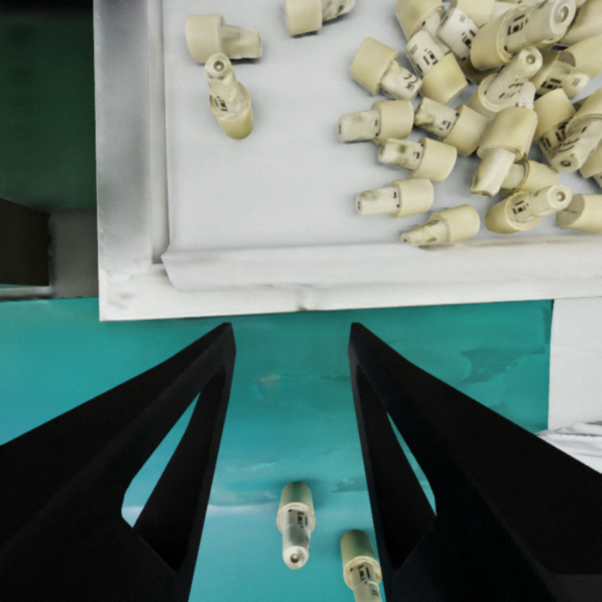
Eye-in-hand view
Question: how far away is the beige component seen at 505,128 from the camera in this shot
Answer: Around 13.4 centimetres.

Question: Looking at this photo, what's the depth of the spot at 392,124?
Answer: I'd estimate 14.8 centimetres.

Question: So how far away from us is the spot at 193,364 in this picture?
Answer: The camera is 6.4 centimetres from the spot at 193,364.

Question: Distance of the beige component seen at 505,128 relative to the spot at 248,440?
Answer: That's roughly 22.5 centimetres.

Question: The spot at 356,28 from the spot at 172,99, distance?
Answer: It's about 12.1 centimetres.

